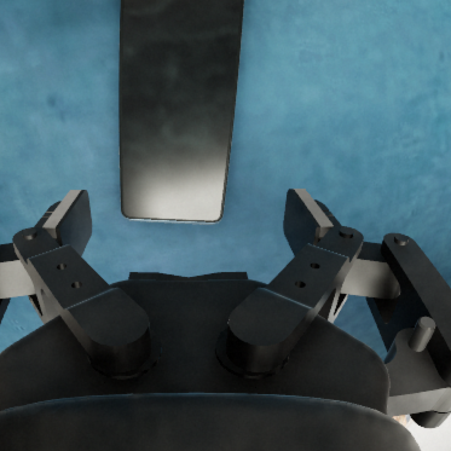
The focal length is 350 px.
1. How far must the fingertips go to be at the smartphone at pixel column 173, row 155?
2.9in.
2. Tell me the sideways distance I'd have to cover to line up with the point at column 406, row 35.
6.0in right.
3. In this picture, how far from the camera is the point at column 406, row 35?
7.4in.
